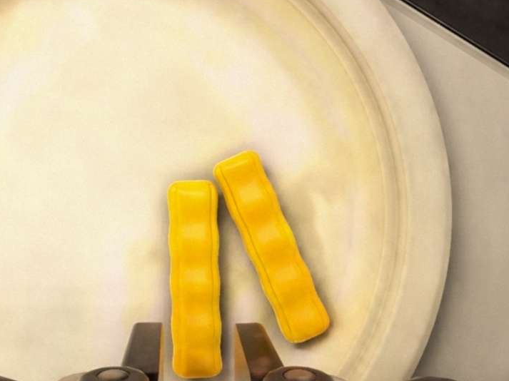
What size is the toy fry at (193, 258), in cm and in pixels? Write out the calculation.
Actual size ≈ 5.2 cm
Edges: (191, 180), (198, 377)
Size in pixels = √((198 − 191)² + (377 − 180)²) = 197 px
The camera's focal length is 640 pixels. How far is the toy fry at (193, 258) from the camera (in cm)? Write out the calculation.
Depth = focal length × actual size ÷ size in pixels = 640 × 5.2 ÷ 197 = 16.9 cm
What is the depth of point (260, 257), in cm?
16.8
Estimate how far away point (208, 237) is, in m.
0.17
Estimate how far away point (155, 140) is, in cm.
17.6
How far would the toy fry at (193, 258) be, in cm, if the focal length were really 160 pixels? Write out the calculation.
Depth = focal length × actual size ÷ size in pixels = 160 × 5.2 ÷ 197 = 4.2 cm
